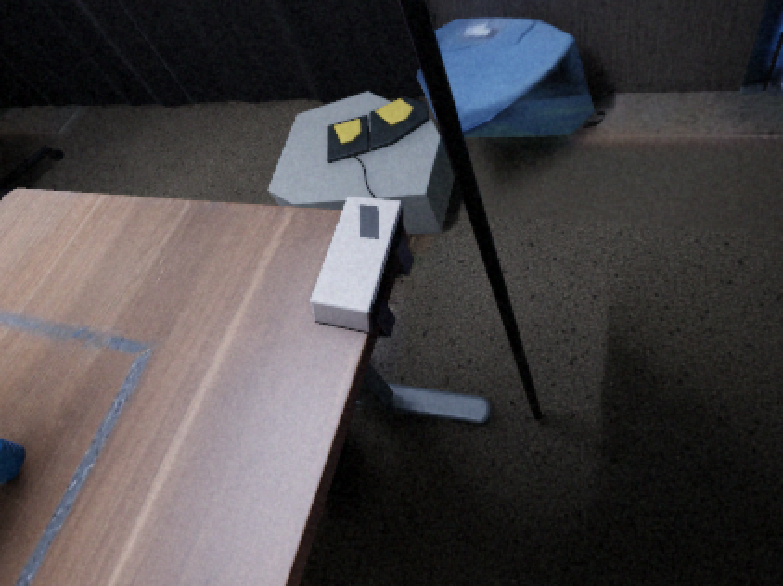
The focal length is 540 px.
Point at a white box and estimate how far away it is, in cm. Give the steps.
Position in the image: (370, 254)
Endpoints: (338, 327), (375, 198)
Apparent span = √((375 − 338)² + (327 − 198)²) = 134 px
Real span ≈ 15.0 cm
Distance = focal length × real span / apparent span = 540 × 15.0 / 134 = 60.4 cm
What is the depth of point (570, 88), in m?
1.60
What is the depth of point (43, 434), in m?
0.60
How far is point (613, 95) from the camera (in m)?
1.82
